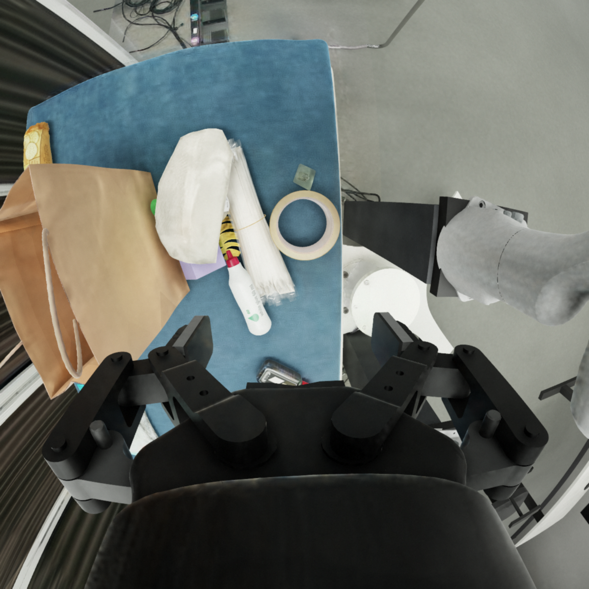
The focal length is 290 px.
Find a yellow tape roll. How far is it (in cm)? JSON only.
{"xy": [329, 232], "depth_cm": 40.2}
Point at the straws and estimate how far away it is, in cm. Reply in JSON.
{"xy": [264, 261], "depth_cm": 41.2}
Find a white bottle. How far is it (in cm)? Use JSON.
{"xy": [250, 303], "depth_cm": 43.0}
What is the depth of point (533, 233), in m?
0.265
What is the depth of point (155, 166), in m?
0.390
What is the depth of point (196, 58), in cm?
33.5
